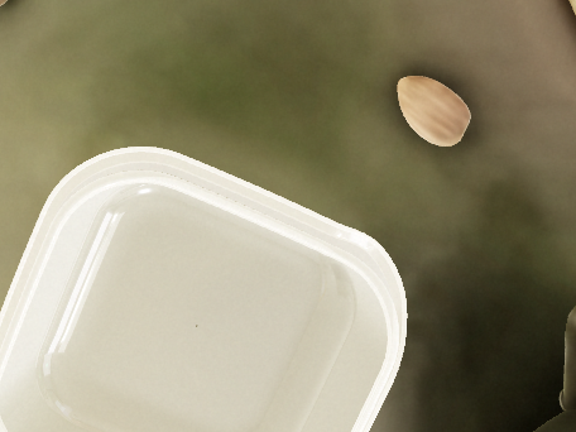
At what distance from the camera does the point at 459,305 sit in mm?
281

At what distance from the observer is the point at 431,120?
26.0cm

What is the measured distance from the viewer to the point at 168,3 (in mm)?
258

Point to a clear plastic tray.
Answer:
(78, 369)

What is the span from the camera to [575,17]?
0.263 m

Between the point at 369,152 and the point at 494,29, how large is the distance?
42 millimetres

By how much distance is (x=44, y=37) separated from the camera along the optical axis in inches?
10.21

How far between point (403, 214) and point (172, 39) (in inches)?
2.86

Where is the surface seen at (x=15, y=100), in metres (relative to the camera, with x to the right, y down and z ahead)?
(-0.067, -0.028, 0.263)

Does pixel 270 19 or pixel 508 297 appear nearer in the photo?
pixel 270 19

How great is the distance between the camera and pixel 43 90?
262mm

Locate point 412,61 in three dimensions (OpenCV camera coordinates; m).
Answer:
(0.031, -0.038, 0.264)

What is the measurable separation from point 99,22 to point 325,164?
0.215ft

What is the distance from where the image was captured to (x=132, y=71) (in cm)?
26.2

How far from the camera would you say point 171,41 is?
0.261 meters

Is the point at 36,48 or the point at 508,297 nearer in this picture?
the point at 36,48

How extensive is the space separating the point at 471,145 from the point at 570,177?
0.088 ft
